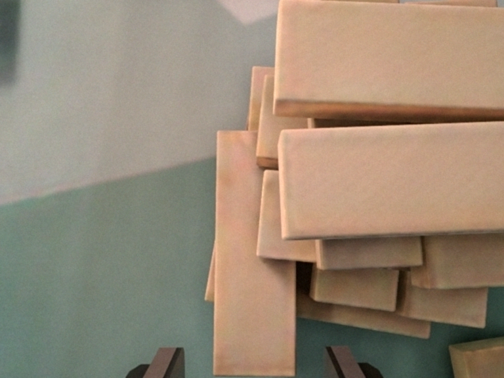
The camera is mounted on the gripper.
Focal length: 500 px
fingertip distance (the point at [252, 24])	5.6 inches
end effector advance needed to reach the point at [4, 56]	2.8 inches
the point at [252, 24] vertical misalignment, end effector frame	4.8 inches up
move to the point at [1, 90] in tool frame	4.1 inches to the left, 3.7 inches up, 2.7 inches forward
